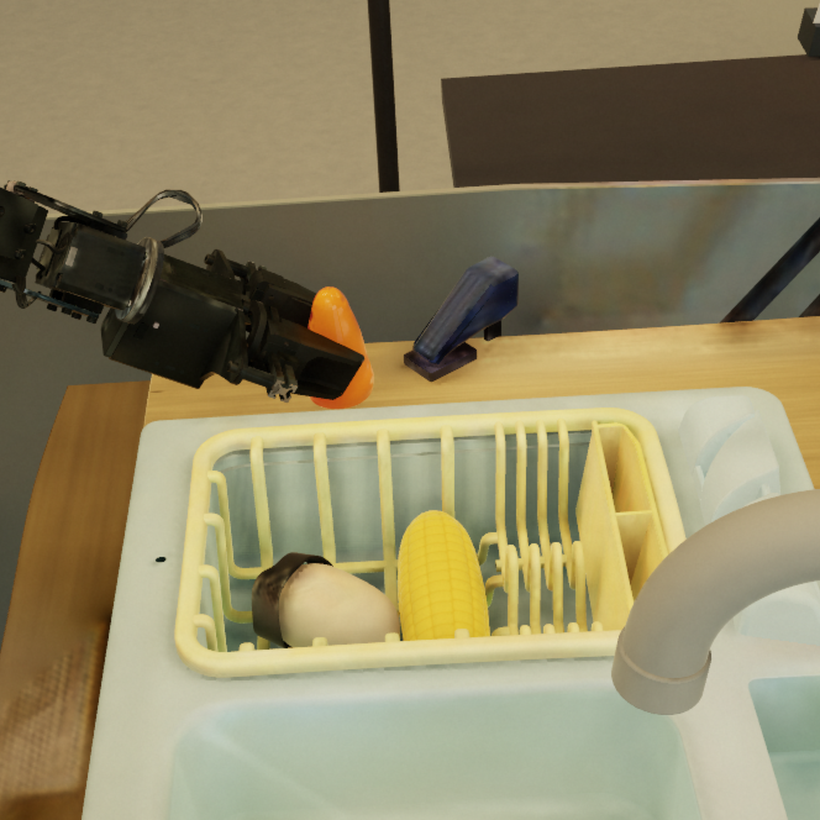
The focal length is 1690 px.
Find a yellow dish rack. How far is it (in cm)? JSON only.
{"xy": [610, 502], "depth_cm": 63.3}
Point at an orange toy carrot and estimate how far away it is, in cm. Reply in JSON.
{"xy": [332, 304], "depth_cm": 76.8}
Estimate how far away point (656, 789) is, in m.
0.58
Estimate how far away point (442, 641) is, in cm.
57.8
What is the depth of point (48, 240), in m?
0.76
